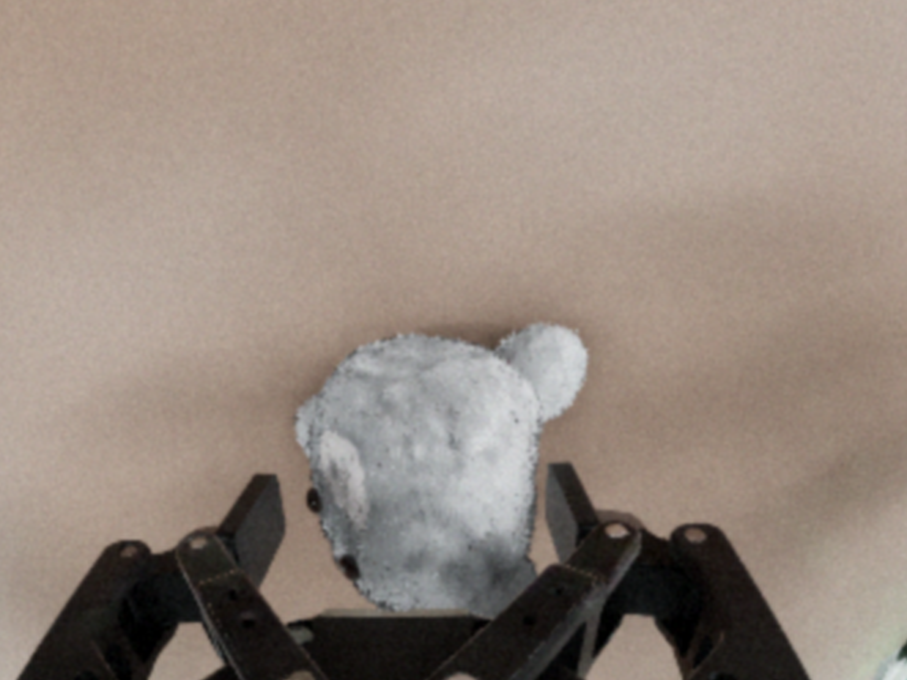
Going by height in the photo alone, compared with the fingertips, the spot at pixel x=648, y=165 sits higher.
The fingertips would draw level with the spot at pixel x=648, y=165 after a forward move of 37 mm.
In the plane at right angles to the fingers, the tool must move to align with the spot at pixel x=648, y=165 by 89 mm to the right and 112 mm up.
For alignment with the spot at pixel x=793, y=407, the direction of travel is right.
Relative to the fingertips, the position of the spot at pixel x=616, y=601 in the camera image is lower.
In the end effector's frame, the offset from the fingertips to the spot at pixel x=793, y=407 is 181 mm to the right, 12 mm up and 38 mm forward.
